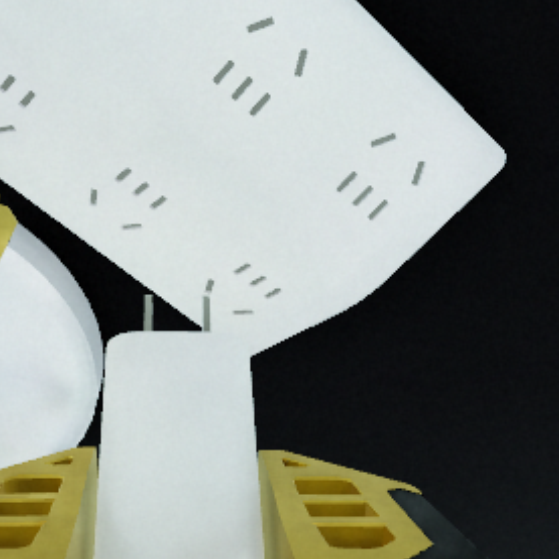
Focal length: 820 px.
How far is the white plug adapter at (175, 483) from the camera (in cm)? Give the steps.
True size ≈ 2.8 cm
Endpoints: (98, 483), (258, 483)
Size in the image = 258 − 98 = 160 px
Distance = focal length × true size / size in the image = 820 × 2.8 / 160 = 14.3 cm
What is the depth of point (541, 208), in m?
0.260
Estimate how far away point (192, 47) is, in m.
0.202
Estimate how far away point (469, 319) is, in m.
0.289
